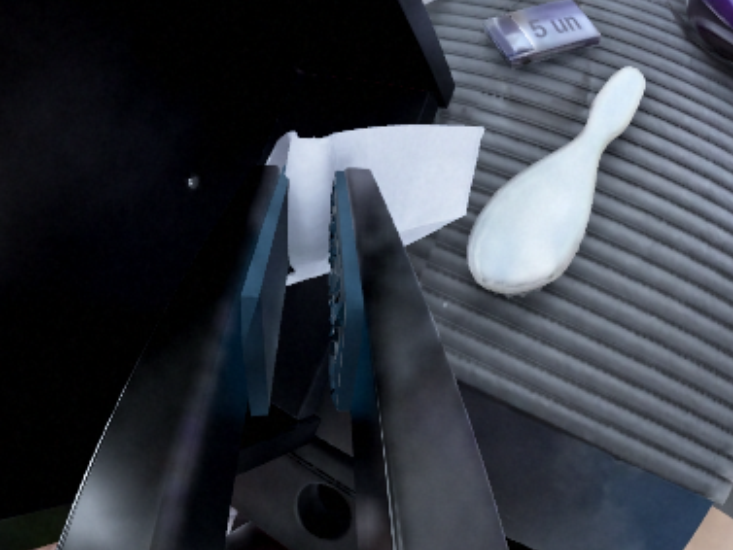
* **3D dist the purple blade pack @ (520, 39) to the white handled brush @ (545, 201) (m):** 0.10
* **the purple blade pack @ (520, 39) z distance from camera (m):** 0.17
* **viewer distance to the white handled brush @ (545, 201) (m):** 0.15
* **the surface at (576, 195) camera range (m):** 0.15
